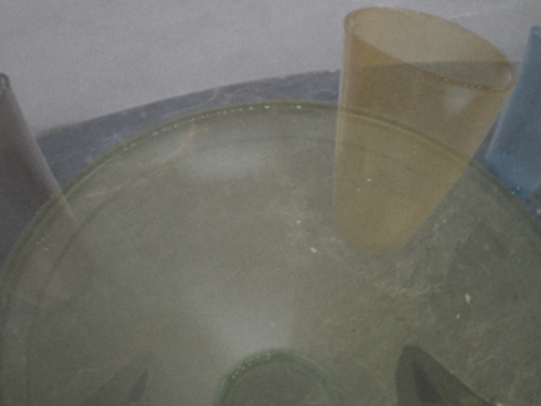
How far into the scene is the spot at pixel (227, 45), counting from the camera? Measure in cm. Looks like 32.6 cm.
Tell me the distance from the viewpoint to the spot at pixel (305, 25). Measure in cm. Estimated at 33.5 cm.
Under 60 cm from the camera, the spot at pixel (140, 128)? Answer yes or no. yes
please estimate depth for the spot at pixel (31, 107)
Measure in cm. Close to 28.9 cm.
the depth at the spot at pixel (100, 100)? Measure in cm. 31.8 cm or so.
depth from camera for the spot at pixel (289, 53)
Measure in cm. About 35.4 cm from the camera.
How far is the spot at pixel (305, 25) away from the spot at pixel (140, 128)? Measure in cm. Straight line: 21.7 cm.
